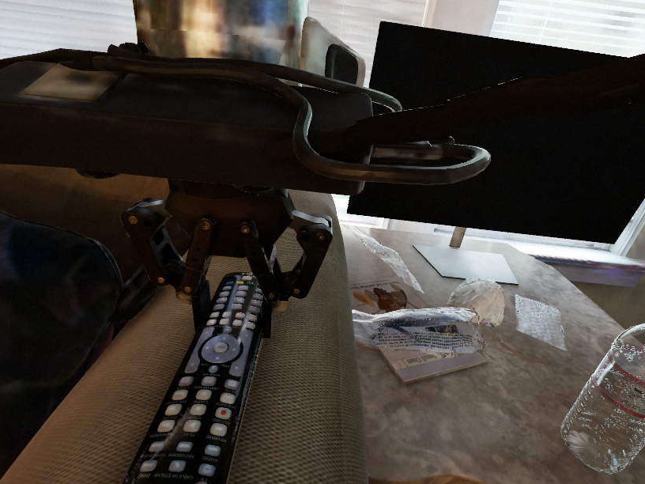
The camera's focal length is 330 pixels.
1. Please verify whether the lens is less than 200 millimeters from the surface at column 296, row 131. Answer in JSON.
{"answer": true}
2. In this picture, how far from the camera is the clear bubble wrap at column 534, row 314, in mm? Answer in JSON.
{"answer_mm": 618}
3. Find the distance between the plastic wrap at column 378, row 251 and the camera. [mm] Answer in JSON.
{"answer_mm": 717}
